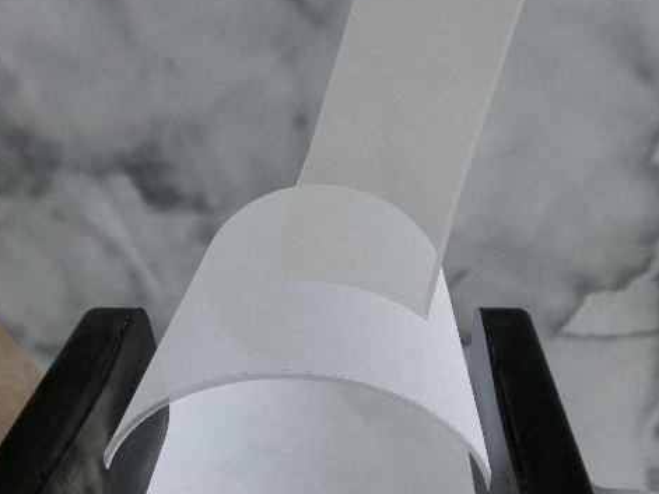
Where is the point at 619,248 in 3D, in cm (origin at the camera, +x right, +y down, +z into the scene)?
(5.3, 0.0, 11.2)

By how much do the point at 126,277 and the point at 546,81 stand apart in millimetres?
82

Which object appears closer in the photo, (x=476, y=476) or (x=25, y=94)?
(x=476, y=476)

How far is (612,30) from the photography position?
0.302ft

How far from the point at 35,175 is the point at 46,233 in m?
0.011

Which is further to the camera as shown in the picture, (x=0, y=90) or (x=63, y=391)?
(x=0, y=90)

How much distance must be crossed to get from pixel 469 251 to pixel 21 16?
80 mm

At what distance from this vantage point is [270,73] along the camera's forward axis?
3.87 inches

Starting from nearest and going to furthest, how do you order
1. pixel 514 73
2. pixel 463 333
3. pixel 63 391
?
1. pixel 63 391
2. pixel 514 73
3. pixel 463 333

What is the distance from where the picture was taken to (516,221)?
4.33 inches

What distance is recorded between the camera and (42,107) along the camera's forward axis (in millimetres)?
103

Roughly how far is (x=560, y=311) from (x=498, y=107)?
0.146ft

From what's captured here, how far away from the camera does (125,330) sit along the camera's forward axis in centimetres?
7.8

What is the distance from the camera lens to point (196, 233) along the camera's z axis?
0.375ft

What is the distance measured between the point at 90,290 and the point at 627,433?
0.118 metres

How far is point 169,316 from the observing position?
0.410ft

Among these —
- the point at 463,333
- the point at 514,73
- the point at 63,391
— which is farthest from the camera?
the point at 463,333

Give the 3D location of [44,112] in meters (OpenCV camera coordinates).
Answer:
(-0.045, -0.021, 0.104)

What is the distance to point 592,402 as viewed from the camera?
5.23 inches

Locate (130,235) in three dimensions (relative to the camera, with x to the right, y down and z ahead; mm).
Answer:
(-35, -2, 115)

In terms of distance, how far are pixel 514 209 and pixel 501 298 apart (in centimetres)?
2.0

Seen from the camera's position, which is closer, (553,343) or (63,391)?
(63,391)

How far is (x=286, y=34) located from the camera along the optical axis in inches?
3.74
